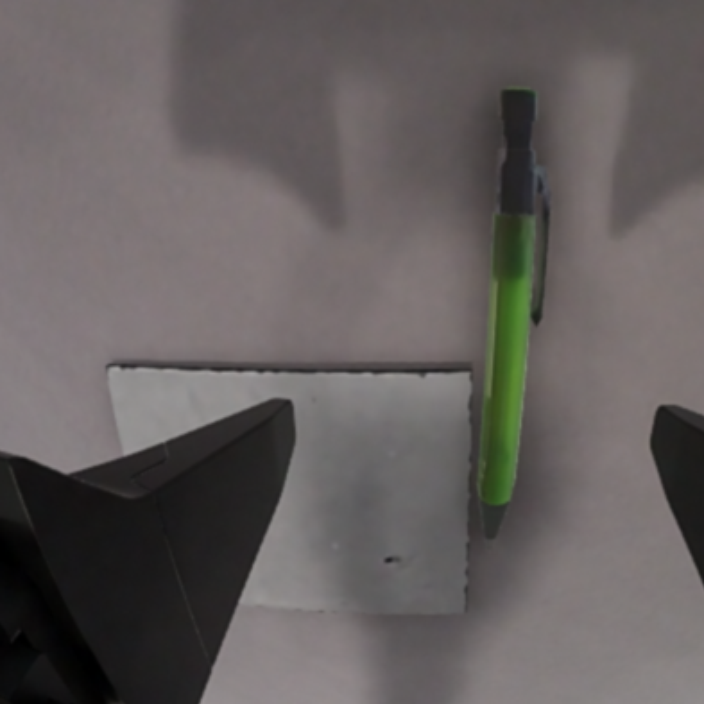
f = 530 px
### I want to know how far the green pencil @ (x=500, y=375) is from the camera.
15.1 cm

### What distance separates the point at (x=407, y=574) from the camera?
19.2 cm

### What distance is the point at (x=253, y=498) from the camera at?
9.2 cm

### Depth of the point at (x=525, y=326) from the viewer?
14.6 cm

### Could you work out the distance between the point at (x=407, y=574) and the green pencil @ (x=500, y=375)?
9.3 cm

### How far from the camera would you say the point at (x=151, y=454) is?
7.7 cm

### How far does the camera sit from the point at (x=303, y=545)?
19.5 cm

